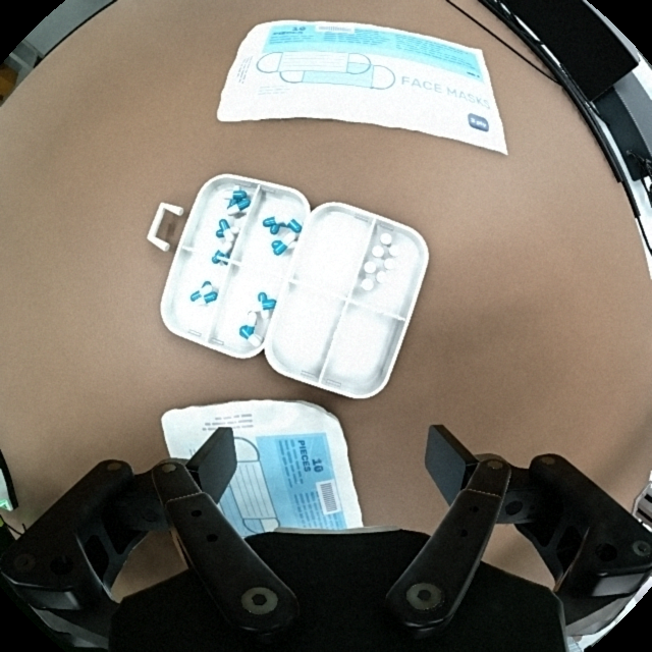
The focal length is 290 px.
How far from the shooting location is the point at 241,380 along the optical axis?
0.194 metres

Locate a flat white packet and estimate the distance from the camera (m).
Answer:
(345, 91), 0.172 m

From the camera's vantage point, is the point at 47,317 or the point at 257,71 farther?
the point at 47,317

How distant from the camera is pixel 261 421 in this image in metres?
0.188

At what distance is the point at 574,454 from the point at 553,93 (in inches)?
15.87

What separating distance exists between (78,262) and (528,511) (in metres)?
0.339

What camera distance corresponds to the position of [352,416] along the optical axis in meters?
0.195

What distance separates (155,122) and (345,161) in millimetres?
183

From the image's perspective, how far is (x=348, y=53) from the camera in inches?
6.54

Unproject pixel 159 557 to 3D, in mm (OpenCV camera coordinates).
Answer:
(-185, 257, 207)

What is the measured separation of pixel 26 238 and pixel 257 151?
0.960 feet

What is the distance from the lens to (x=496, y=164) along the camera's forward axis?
184 millimetres

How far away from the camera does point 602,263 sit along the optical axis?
187mm

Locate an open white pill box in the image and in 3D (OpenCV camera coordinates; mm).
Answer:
[263, 265], at (-39, -38, 175)

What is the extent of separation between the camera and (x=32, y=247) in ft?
0.623

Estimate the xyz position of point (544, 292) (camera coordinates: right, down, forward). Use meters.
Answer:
(0.181, -0.027, 0.189)

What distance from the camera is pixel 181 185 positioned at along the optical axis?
0.187 m
